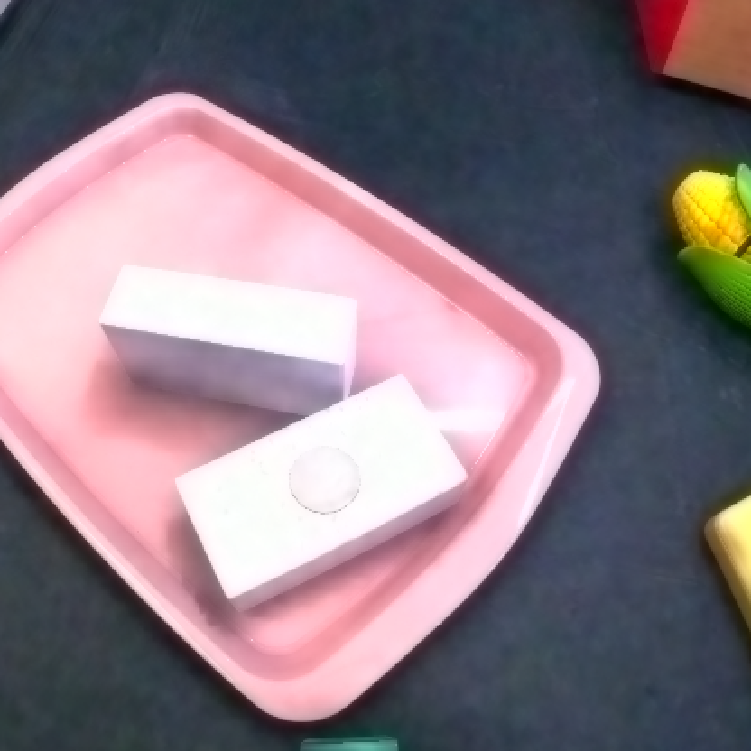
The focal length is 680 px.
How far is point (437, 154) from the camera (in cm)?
27.3
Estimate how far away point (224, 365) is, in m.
0.192
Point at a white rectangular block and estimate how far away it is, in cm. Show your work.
Position in the image: (282, 340)
Edge pixels: (99, 321), (355, 361)
Apparent size = sqrt((355 - 99)^2 + (361 - 321)^2) = 259 px
Physical size: about 7.3 cm
Depth = focal length * physical size / apparent size = 680 * 7.3 / 259 = 19.2 cm
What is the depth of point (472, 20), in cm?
32.7
